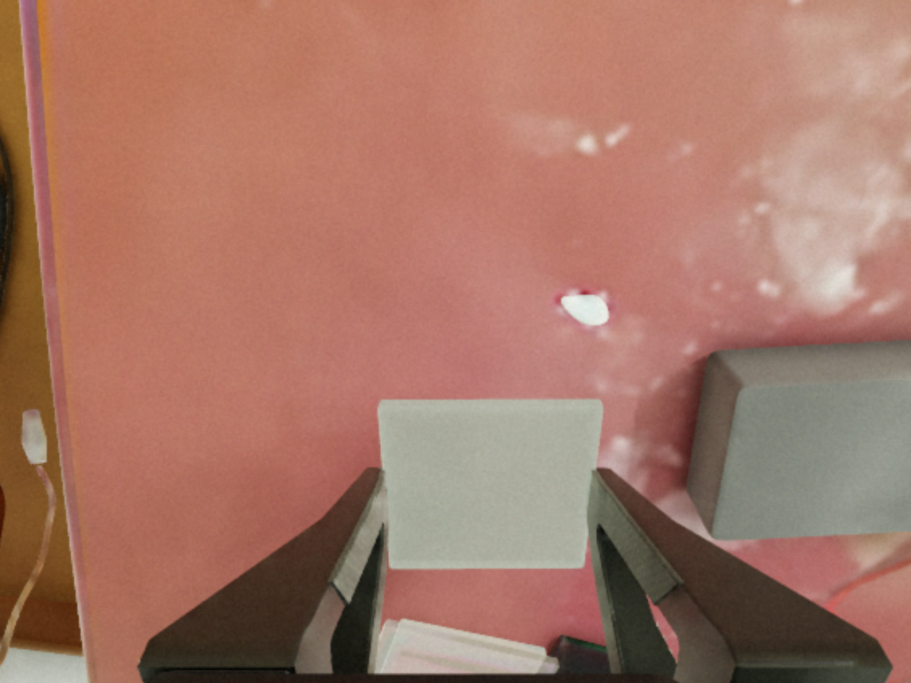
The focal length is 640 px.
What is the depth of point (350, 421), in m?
0.197
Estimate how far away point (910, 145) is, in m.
0.162
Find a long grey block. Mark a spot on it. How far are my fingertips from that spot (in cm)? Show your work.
Where the fingertips would meet: pixel (487, 488), depth ≈ 16.3 cm
Long grey block: pixel (844, 429), depth ≈ 17.1 cm
Forward = object depth - fingertip depth = 17.1 - 16.3 = 0.8 cm
Right of the fingertips ≈ 9.6 cm
Down from the fingertips ≈ -1.4 cm
Distance = √(forward² + right² + down²) = √(0.8² + 9.6² + (-1.4)²) = 9.7 cm
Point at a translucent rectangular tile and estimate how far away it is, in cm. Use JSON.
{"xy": [489, 508], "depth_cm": 16.1}
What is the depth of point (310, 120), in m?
0.160
